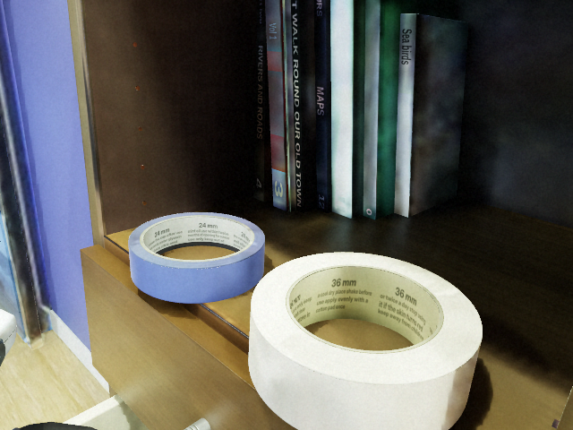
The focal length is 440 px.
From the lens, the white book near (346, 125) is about 413 mm away.
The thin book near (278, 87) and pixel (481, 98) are 227 mm apart.
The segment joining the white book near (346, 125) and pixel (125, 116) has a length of 194 mm.
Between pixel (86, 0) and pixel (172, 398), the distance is 279 mm.
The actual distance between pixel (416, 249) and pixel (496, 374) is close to 152 mm.
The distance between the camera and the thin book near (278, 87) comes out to 412 mm.
